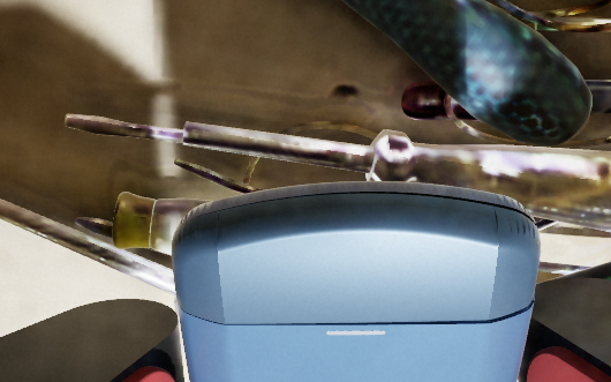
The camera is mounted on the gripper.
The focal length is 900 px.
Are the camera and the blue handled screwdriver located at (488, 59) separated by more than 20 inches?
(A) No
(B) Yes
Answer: A
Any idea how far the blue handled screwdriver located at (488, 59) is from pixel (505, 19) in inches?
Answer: 0.4 inches
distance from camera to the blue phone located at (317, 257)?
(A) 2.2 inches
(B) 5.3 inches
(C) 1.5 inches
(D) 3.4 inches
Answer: B
